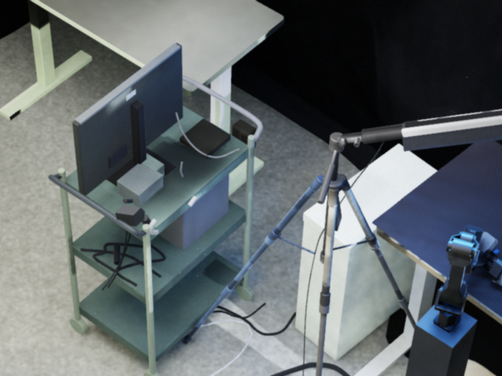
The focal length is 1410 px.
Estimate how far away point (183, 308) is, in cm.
526.7
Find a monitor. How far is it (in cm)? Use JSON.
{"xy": [118, 142], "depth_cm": 460.4}
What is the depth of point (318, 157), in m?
6.017
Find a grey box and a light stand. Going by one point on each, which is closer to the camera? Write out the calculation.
Grey box: pixel (150, 187), depth ≈ 465.4 cm
Light stand: pixel (487, 124), depth ≈ 399.8 cm
Depths: 399.8 < 465.4
Closer: light stand
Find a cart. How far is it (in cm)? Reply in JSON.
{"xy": [121, 301], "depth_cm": 527.8}
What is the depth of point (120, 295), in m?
5.298
